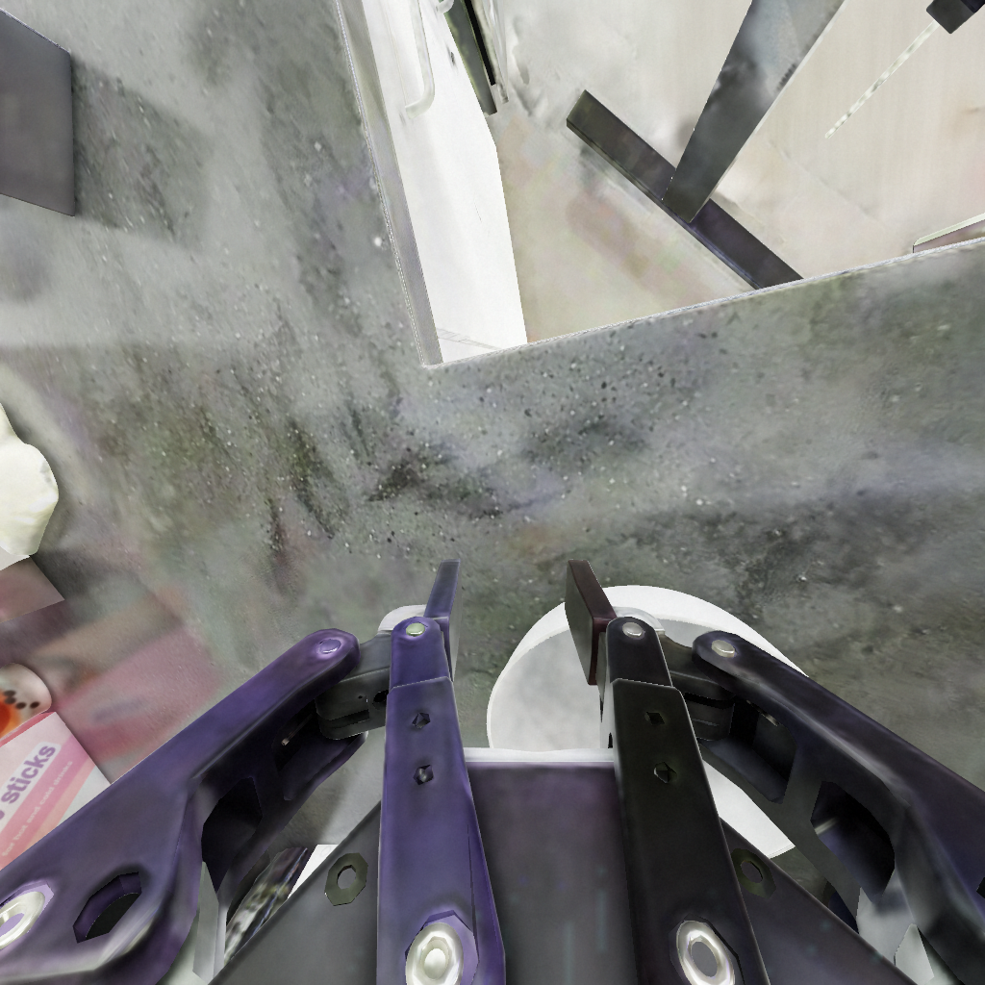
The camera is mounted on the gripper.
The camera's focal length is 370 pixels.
(1) Distance from the end of the fingers to the spot at pixel (775, 450), please. Reply in plain English.
Solution: The gap between the jaw tips and the spot at pixel (775, 450) is about 16.3 cm.
(2) how far in front of the tool tip is the spot at pixel (810, 388), along the approach
Reply in plain English.
Solution: Along the tool axis, the spot at pixel (810, 388) sits beyond the tool tip by 7.0 cm.
(3) To get the spot at pixel (152, 406) straight ahead of the gripper, up or down in its camera view? Reply in plain English.
Solution: To aim directly at the spot at pixel (152, 406), the end effector must shift, in its own camera frame, up.
(4) How much approach distance remains between the fingertips and the spot at pixel (152, 406)? Reply in plain English.
Solution: The along-axis distance from the fingertips to the spot at pixel (152, 406) works out to 16.3 cm.
(5) Determine whether the spot at pixel (152, 406) is positioned to the right of the gripper in the frame. Answer yes or no.
Solution: No.
